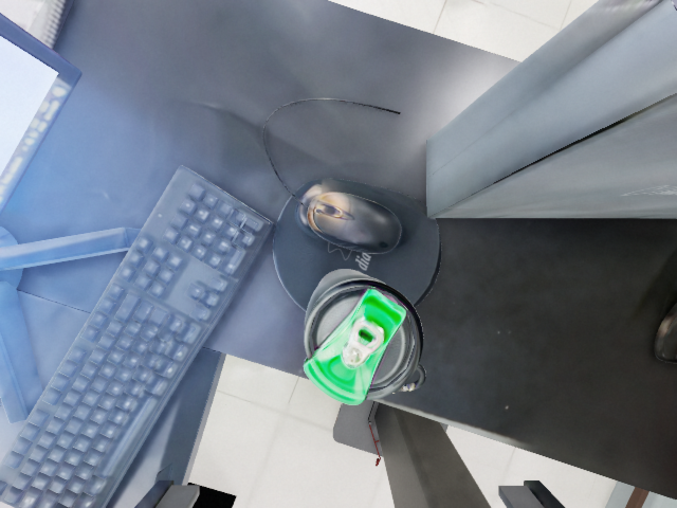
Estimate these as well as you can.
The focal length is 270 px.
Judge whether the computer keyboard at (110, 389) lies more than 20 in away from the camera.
no
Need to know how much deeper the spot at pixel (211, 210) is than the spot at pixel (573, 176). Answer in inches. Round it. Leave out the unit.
5
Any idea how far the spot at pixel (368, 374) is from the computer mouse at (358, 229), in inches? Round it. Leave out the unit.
7
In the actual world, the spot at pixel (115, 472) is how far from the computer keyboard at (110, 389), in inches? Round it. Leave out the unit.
4
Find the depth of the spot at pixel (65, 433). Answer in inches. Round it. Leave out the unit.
12
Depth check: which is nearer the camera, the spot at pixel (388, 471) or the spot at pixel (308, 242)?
spot at pixel (308, 242)
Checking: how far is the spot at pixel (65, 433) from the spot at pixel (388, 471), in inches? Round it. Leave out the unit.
30
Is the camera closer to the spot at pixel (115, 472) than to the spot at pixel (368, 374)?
no
